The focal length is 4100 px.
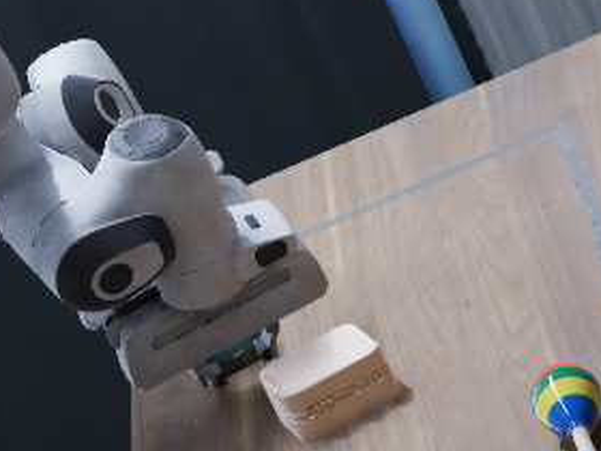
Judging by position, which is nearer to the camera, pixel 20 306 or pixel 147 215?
pixel 147 215

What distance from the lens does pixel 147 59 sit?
17.568 ft

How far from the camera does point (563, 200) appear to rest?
3.816 meters

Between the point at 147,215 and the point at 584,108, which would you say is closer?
the point at 147,215

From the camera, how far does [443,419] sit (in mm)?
3466

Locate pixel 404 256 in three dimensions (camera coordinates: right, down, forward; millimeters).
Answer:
(98, 29, 3862)

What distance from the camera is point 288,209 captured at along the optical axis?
412.8 cm

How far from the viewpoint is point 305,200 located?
412.9 centimetres

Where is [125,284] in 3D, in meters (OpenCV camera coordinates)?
(-0.152, 0.051, 3.559)

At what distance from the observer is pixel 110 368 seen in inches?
216.46

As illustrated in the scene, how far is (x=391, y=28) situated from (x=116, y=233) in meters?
1.848

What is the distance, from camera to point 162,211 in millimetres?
3559

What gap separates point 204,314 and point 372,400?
210 mm

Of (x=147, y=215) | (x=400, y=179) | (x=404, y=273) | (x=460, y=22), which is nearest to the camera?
(x=147, y=215)

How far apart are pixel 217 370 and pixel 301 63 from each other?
165.8 cm

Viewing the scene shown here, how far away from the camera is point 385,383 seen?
139.57 inches
